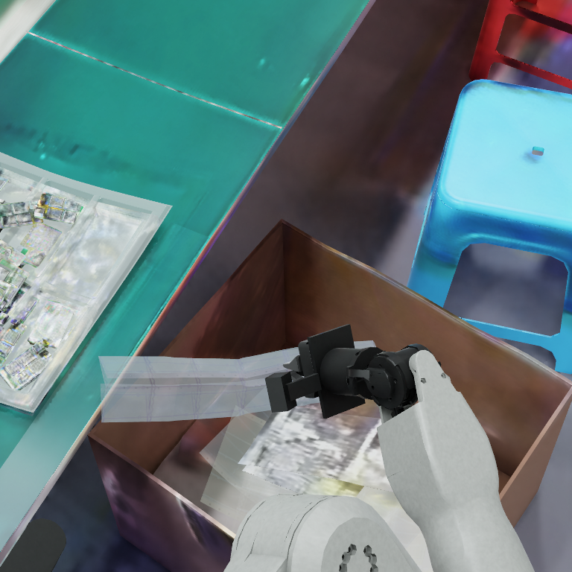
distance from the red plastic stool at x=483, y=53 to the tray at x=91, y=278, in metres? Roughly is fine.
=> About 1.4 metres apart.
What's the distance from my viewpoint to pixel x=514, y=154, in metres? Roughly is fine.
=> The camera is 2.1 metres from pixel x=514, y=154.
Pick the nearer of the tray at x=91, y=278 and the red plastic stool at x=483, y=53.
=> I'd say the tray.
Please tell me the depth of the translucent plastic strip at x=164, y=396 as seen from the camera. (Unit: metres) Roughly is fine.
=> Looks like 1.5 metres.
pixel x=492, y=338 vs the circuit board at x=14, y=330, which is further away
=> Looks like pixel x=492, y=338.
